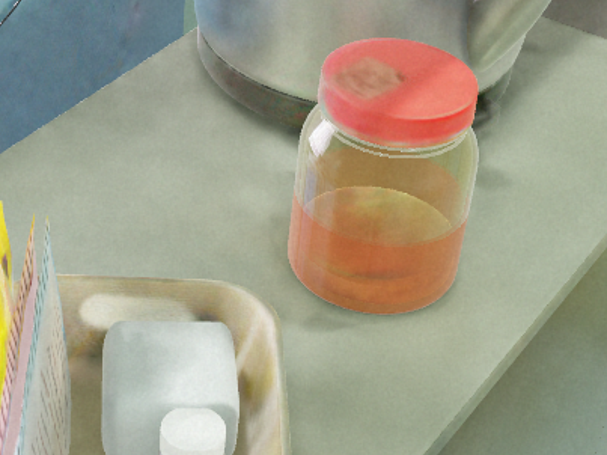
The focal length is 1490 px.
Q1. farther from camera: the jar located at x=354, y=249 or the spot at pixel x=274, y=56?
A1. Looks like the spot at pixel x=274, y=56.

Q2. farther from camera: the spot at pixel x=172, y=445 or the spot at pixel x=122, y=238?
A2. Looks like the spot at pixel x=122, y=238.

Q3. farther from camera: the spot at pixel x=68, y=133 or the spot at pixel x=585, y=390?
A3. Looks like the spot at pixel x=585, y=390.

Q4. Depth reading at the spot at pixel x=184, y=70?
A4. The camera is 103.6 cm from the spot at pixel x=184, y=70.

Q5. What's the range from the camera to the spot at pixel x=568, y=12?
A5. Somewhere near 113.4 cm.

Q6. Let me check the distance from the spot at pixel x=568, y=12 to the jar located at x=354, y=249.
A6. Somewhere around 40.3 cm.

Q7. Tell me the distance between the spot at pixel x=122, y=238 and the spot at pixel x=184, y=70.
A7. My estimate is 20.0 cm.

